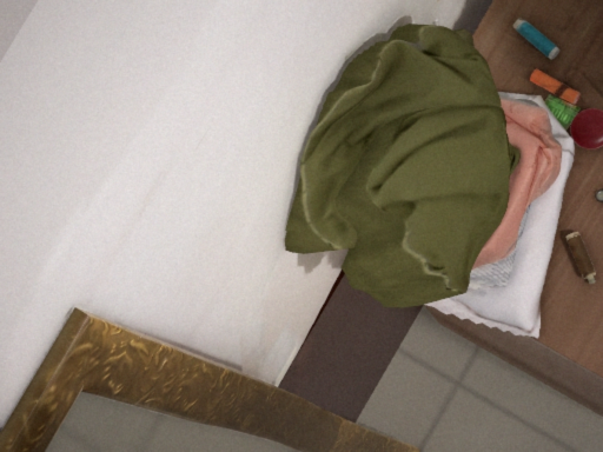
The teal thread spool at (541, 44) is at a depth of 5.2 feet.
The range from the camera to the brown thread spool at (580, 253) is 5.0 feet.
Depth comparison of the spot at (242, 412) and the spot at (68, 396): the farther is the spot at (242, 412).
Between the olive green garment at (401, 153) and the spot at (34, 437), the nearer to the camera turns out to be the spot at (34, 437).
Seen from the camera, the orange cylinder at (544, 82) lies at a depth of 5.2 feet.
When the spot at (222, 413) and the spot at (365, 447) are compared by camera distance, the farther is the spot at (365, 447).
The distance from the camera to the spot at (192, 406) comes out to 4.4 feet.
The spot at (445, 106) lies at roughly 4.5 feet from the camera.
